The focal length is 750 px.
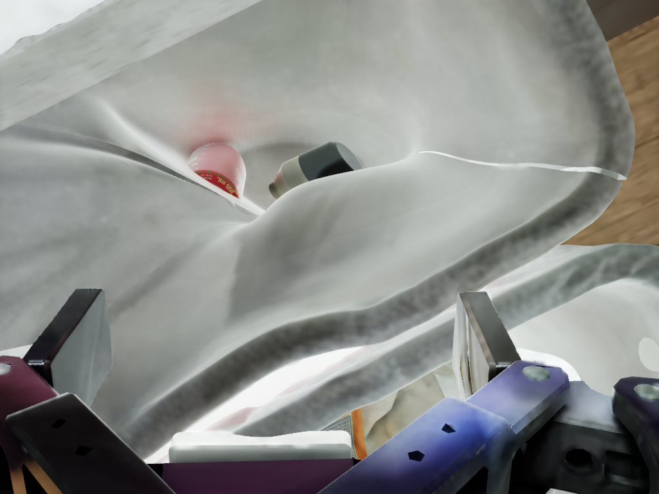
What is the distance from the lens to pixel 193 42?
55.4 cm

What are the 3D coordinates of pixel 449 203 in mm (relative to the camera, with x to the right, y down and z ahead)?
(74, -27, 462)

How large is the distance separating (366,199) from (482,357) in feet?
1.191

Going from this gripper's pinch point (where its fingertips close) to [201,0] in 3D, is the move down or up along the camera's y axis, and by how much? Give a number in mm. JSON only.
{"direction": "up", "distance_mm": 65}

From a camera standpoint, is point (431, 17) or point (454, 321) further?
point (431, 17)

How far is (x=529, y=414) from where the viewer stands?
127 millimetres

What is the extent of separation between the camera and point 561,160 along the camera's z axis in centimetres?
38.2

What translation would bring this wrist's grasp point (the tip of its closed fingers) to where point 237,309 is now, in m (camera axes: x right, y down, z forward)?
(-0.040, 0.020, 0.225)

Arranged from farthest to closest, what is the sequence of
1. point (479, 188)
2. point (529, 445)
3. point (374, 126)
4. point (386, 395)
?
1. point (374, 126)
2. point (479, 188)
3. point (386, 395)
4. point (529, 445)

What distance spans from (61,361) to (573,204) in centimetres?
25.9

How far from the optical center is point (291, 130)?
788mm

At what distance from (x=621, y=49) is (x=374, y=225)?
742 mm

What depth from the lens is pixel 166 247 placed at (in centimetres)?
49.1

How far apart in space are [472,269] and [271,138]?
1.621ft

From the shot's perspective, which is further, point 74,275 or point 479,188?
point 479,188

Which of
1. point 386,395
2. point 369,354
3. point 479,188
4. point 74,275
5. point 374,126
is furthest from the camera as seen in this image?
point 374,126

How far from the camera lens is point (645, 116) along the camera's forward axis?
41.41 inches

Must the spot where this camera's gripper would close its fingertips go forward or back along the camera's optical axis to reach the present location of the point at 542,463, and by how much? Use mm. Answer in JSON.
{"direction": "back", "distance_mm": 59}

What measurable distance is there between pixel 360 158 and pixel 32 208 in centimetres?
44.7

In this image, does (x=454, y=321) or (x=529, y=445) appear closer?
(x=529, y=445)

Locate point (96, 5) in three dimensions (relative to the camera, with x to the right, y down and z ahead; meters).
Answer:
(-0.042, -0.043, 0.135)

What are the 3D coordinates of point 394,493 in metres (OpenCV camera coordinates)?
(0.009, 0.034, 0.103)

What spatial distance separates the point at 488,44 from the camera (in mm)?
432

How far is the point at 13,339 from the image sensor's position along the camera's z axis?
377 millimetres

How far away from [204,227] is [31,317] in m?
0.173

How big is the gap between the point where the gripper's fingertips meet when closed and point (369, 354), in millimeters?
185

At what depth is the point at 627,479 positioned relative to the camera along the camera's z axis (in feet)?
0.446
